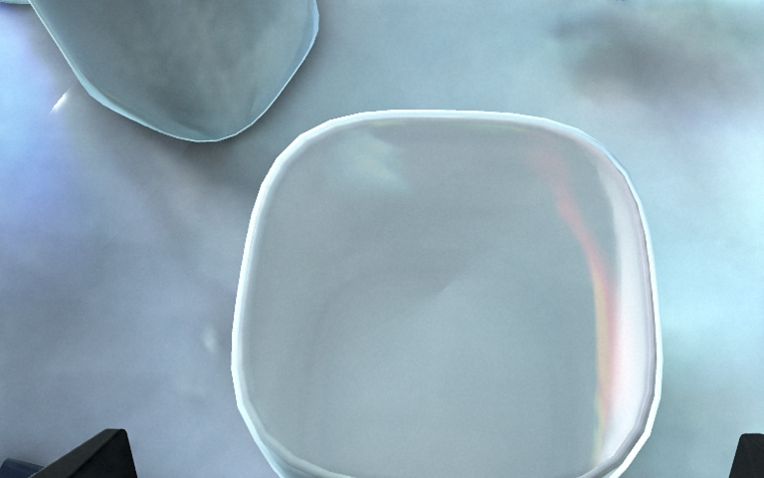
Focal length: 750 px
finger alignment to the spot at column 1, row 468 (centimeters; count left and down as positive) = [11.1, 6.6]
in-plane offset from the gripper axis to the spot at column 8, row 473 (centimeters; count left and down as positive) = [10.9, 6.7]
gap fingertips the spot at column 12, row 469 (centimeters) = 14.0
fingers to the spot at column 8, row 473 forward along the gripper's axis (centimeters) = 5.8
gripper advance to level with the spot at column 1, row 468 (centimeters) = 5.9
